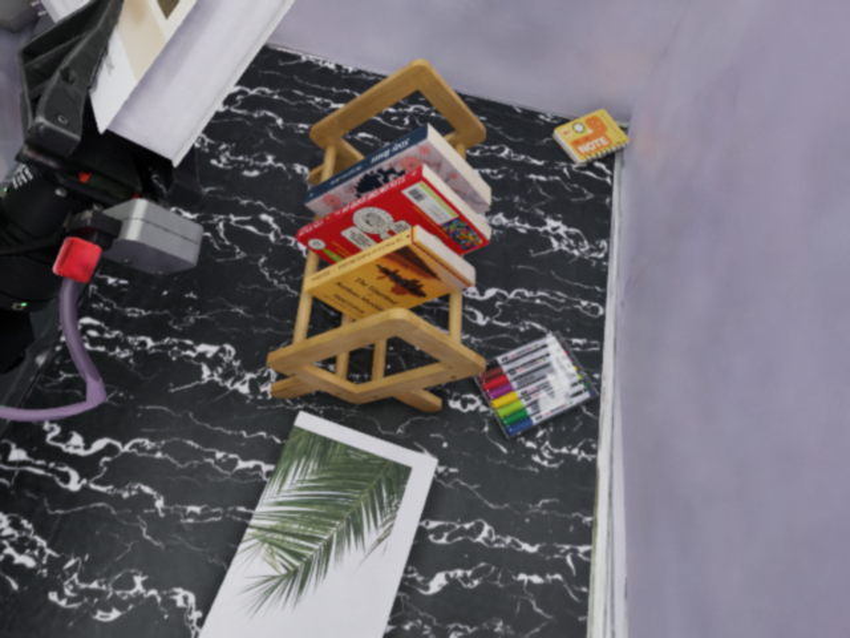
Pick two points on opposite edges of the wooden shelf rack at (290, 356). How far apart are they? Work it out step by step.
Physical size ≈ 22.5 cm
Opposite edges: (295, 324), (480, 374)
Size in pixels = √((480 − 295)² + (374 − 324)²) = 192 px
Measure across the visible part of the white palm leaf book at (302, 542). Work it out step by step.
Physical size ≈ 17.3 cm
Opposite edges: (248, 523), (400, 577)
Size in pixels = √((400 − 248)² + (577 − 523)²) = 161 px
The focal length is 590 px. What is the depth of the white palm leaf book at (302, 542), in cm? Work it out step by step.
Distance = focal length × physical size ÷ size in pixels = 590 × 17.3 ÷ 161 = 63.4 cm
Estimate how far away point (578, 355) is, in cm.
81.9
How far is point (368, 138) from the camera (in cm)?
96.2
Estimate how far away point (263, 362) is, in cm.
76.3
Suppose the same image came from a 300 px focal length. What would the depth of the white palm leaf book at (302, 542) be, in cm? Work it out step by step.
Distance = focal length × physical size ÷ size in pixels = 300 × 17.3 ÷ 161 = 32.2 cm
